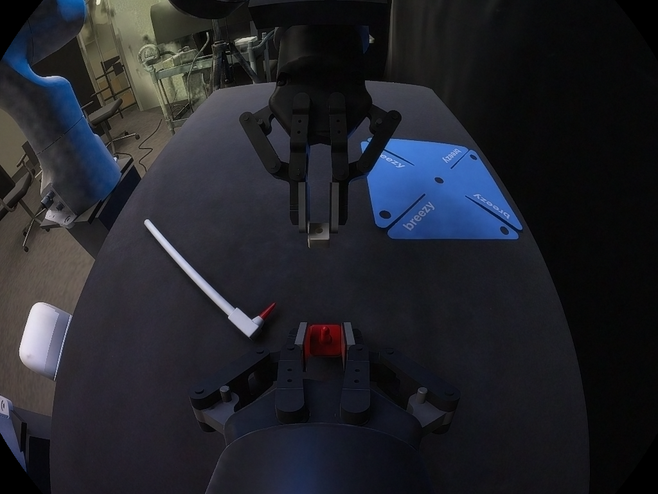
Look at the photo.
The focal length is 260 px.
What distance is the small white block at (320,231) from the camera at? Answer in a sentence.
The small white block at (320,231) sits about 204 mm away.
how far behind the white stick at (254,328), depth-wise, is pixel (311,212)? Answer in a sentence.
Pixel (311,212) sits 95 mm further back.
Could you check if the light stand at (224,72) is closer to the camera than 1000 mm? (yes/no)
Yes
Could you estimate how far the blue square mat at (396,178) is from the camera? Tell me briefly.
Roughly 336 mm from the viewpoint.
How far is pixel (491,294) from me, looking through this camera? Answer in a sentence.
It's roughly 233 mm from the lens.
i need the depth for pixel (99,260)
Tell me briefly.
257 mm, roughly.
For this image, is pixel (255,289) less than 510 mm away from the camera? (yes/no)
Yes
